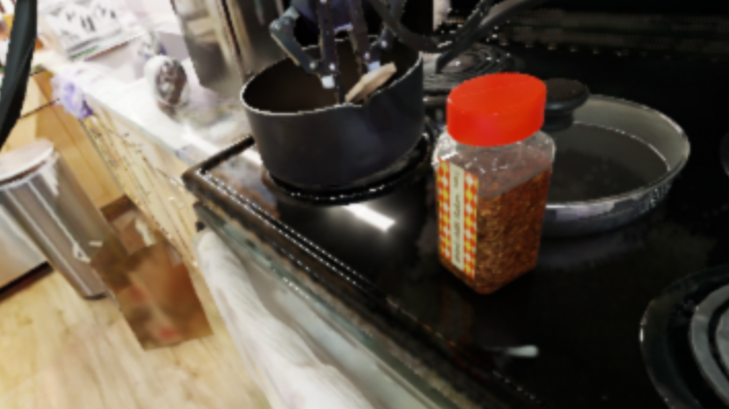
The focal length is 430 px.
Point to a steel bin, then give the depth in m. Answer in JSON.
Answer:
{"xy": [62, 210], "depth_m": 1.495}

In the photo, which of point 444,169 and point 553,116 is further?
point 553,116

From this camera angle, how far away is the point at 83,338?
1541 millimetres

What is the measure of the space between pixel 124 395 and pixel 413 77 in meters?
1.455

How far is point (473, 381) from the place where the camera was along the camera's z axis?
0.287 metres

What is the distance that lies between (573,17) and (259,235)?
56.6 cm

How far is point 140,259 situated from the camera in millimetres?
1428

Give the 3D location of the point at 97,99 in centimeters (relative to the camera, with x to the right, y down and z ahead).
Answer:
(-78.6, -30.7, 118.0)

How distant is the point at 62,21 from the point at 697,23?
197.7 cm

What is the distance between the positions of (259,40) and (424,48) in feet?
1.559

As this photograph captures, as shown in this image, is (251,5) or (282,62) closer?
(282,62)

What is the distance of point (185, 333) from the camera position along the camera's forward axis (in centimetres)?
145.7

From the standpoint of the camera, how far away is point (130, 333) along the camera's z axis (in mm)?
1537

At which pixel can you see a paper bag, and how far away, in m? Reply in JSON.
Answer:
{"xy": [152, 315], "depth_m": 1.382}

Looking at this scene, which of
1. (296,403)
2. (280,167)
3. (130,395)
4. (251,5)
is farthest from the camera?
(130,395)

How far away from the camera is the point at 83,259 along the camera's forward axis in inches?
63.00

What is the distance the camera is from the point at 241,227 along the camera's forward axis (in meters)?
0.480

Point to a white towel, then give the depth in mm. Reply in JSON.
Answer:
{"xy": [321, 397], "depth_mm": 346}

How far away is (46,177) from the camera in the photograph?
1432 millimetres

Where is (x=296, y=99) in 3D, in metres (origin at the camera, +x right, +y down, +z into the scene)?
(-0.101, -0.140, 0.610)
